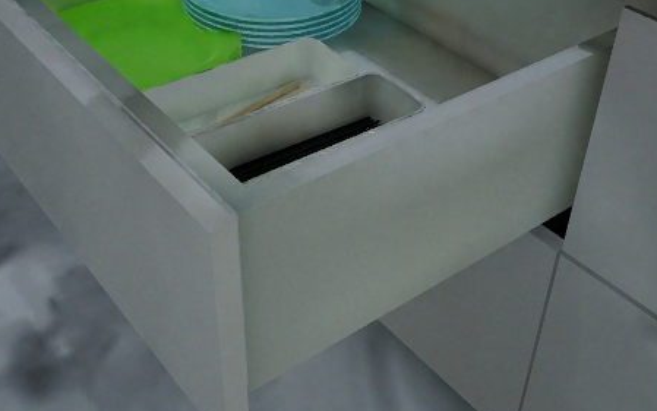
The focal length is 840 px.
Question: distance camera the point at column 161, row 224
Report lengths in inches.
Answer: Around 20.2 inches.

Question: Guess how far the white tray at pixel column 208, row 91 is from the lens. Report lengths in inches.
Answer: Around 32.9 inches.

Question: The point at column 290, row 177 closer than the point at column 375, row 249?
Answer: Yes.

Question: Compute the depth of the point at column 309, row 246 in camera coordinates. Report lengths in inches.
Answer: Around 21.7 inches.

Question: Give me the direct distance from the point at column 369, row 211 to the point at column 290, row 177. Report lengths in inches.
Answer: Around 3.0 inches.

Question: Report the point-to-point distance between the white tray at pixel column 208, row 91 and the point at column 375, row 249. Report lengths in inches.
Answer: Around 12.4 inches.

Question: How far does the camera sit from the point at column 69, row 44 in inches?
Answer: Around 25.3 inches.

Question: Tell me whether the point at column 369, row 211 is closer to the camera than the point at column 226, row 288.
Answer: No.

